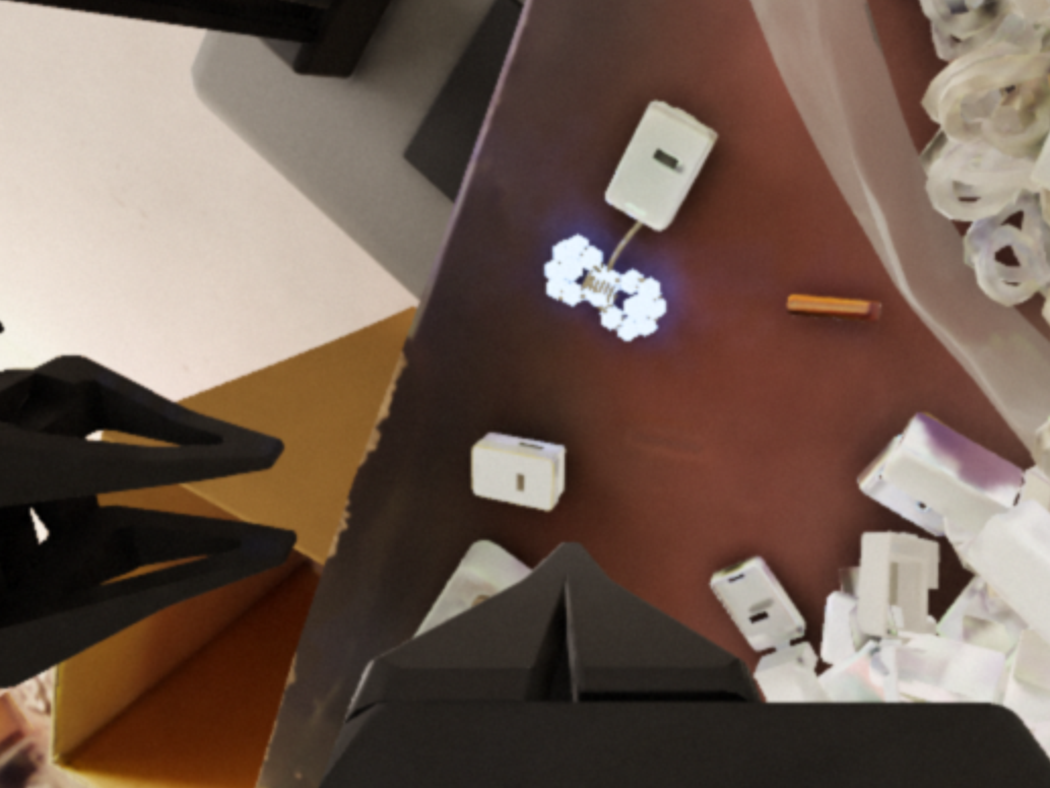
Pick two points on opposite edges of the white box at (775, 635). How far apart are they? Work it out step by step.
Physical size ≈ 1.9 cm
Edge pixels: (752, 647), (804, 622)
Apparent size = √((804 − 752)² + (647 − 622)²) = 58 px
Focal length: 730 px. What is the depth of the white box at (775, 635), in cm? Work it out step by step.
Depth = focal length × physical size ÷ apparent size = 730 × 1.9 ÷ 58 = 23.9 cm
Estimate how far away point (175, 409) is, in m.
0.224
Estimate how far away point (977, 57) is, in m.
0.130
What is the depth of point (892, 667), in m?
0.185
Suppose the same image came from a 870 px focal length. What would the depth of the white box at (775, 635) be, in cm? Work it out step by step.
Depth = focal length × physical size ÷ apparent size = 870 × 1.9 ÷ 58 = 28.5 cm
